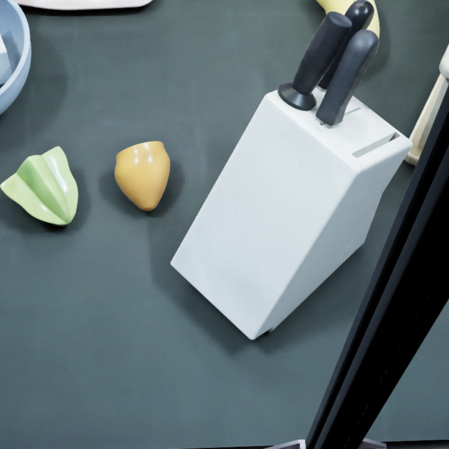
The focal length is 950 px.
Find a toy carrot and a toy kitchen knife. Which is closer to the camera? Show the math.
Toy carrot: pixel (150, 172), depth ≈ 62.7 cm
Toy kitchen knife: pixel (347, 80), depth ≈ 50.8 cm
Comparison: 50.8 < 62.7
Closer: toy kitchen knife
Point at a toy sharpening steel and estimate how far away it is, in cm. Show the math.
Location: (323, 54)
Edges: (291, 106), (338, 12)
Span in pixels = √((338 − 291)² + (106 − 12)²) = 105 px
Physical span ≈ 5.6 cm
Depth = focal length × physical span ÷ span in pixels = 950 × 5.6 ÷ 105 = 50.7 cm
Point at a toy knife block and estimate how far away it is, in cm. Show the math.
Location: (264, 197)
Edges: (229, 319), (355, 97)
Span in pixels = √((355 − 229)² + (319 − 97)²) = 255 px
Physical span ≈ 15.4 cm
Depth = focal length × physical span ÷ span in pixels = 950 × 15.4 ÷ 255 = 57.4 cm
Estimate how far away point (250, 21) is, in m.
0.72
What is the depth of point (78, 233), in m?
0.64
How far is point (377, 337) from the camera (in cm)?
34.5
